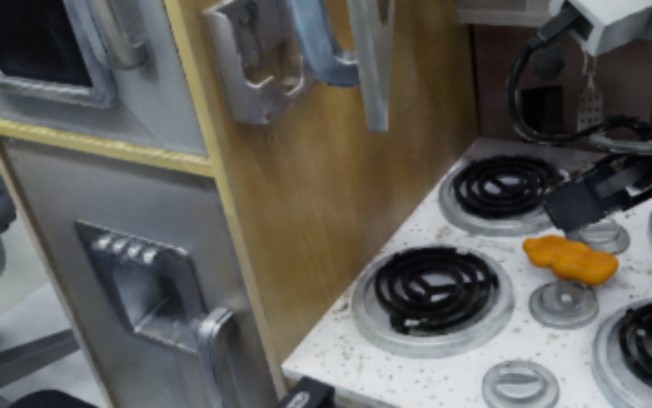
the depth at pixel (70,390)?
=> 147.7 cm
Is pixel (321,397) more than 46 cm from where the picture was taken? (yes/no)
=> no
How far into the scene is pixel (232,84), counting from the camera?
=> 48.7 cm
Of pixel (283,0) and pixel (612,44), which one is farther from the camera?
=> pixel (283,0)
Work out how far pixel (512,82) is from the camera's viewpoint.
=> 35.7 cm
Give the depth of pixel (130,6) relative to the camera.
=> 47.9 cm
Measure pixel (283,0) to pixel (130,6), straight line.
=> 10.0 cm
